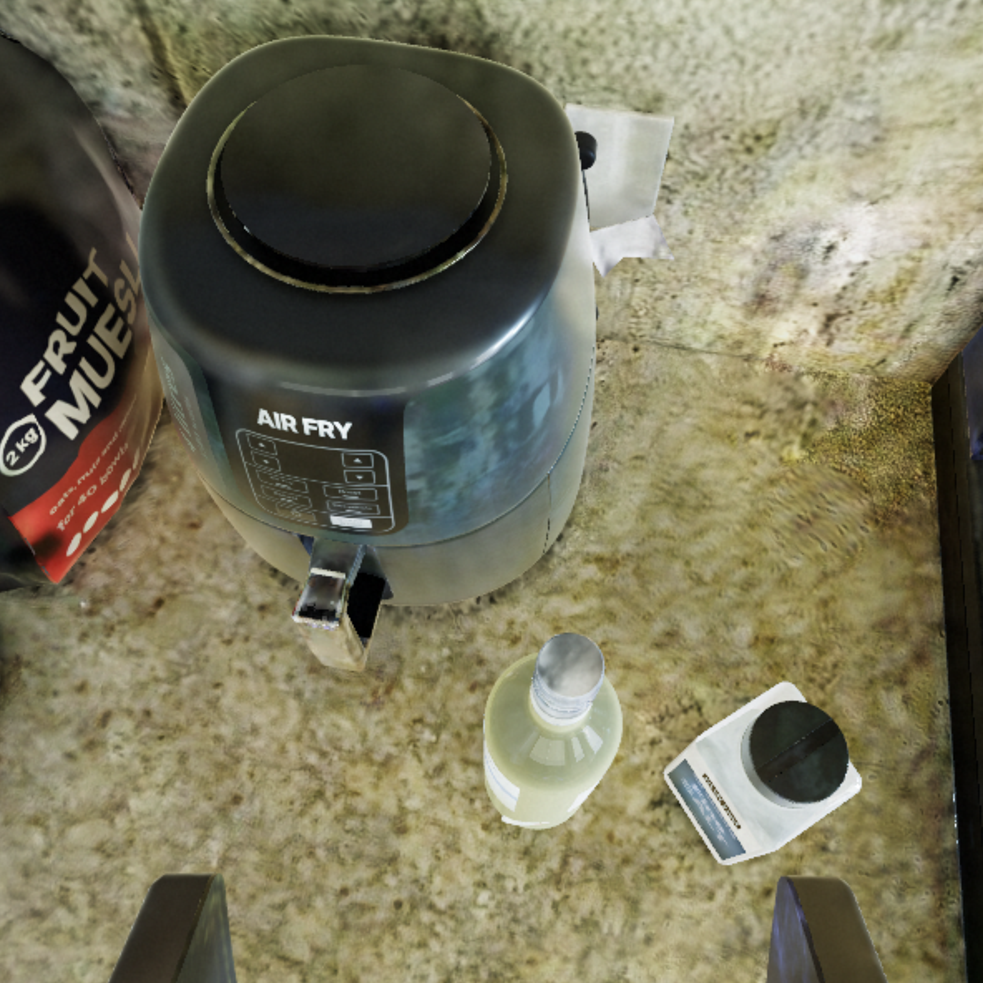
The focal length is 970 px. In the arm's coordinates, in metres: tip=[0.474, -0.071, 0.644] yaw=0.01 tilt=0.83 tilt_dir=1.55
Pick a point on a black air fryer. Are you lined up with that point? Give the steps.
Black air fryer: pixel (359, 299)
Going straight down, the gripper lands at: (489, 932)
Gap right in the picture ≈ -0.067 m
Gap up in the picture ≈ 0.274 m
Picture right, in the arm's axes = (cos(yaw), sin(yaw)) = (cos(0.01), sin(0.01)) = (1.000, 0.010)
Picture up, in the arm's axes = (-sin(yaw), cos(yaw)) = (-0.010, 1.000)
Move = gap right × picture right + gap up × picture up = -0.067 × (1.000, 0.010) + 0.274 × (-0.010, 1.000) = (-0.070, 0.273) m
Target = tip + move = (0.474, -0.071) + (-0.070, 0.273) = (0.404, 0.202) m
Length of the move = √((-0.070)² + 0.273²) = 0.282 m
Lined up (within 0.02 m)? 0.282 ≥ 0.02, so no
